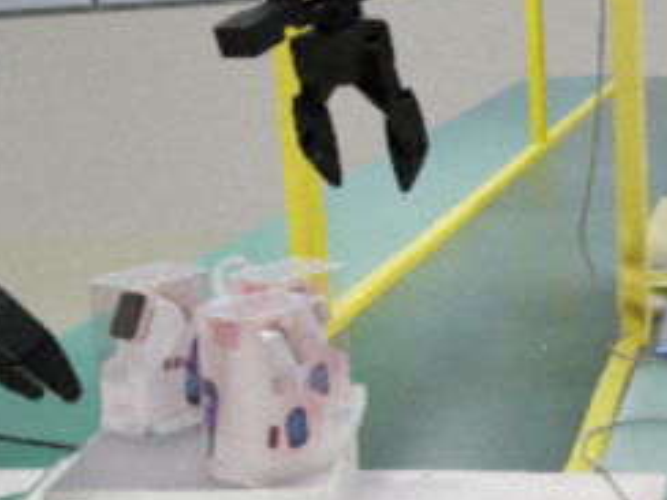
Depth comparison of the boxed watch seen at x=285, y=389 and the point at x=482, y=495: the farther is the point at x=482, y=495.
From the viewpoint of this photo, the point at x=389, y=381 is 1.86 m away.
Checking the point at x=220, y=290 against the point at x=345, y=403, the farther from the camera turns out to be the point at x=220, y=290.
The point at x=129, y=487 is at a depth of 1.17 m.
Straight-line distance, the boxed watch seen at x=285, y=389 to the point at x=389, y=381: 0.71 m.
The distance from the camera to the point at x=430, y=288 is 2.35 m.
